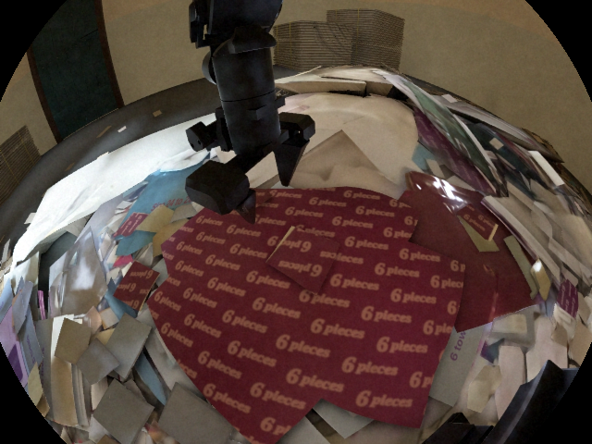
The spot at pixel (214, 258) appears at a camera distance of 30.7cm.
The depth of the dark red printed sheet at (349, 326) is 22.0cm.
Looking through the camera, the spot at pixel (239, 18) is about 12.4cm away.
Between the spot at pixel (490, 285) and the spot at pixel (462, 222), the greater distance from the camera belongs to the spot at pixel (462, 222).
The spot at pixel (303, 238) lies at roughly 30.6cm from the camera.
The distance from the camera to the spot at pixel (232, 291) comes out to 26.8cm.
